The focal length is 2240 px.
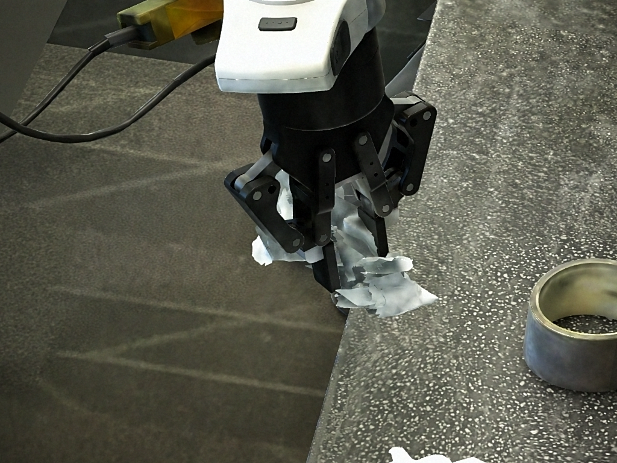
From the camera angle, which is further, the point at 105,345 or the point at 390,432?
the point at 105,345

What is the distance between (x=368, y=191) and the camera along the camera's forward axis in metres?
1.348

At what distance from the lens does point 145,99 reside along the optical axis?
3.063m

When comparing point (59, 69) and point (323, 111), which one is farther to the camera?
point (59, 69)

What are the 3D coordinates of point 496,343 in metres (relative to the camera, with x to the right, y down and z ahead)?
(0.126, 0.075, 1.497)

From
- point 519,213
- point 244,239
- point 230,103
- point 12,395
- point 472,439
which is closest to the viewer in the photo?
point 472,439

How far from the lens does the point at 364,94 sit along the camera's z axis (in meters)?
1.281

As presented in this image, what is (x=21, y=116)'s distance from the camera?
3.031 m

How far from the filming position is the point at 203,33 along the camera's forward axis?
1331 millimetres

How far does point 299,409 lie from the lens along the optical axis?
8.652 ft

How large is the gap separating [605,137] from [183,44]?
5.125 ft

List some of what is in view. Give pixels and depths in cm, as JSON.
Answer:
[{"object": "hollow cylinder", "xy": [578, 286], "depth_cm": 149.8}]

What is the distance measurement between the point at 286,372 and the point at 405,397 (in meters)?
1.226

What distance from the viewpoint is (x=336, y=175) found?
1329 mm

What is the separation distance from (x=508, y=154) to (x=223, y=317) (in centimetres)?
114.5

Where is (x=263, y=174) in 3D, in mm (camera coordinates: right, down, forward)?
(-26, -33, 1308)

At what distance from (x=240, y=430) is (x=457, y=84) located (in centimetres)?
98.7

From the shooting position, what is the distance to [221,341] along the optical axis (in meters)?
2.719
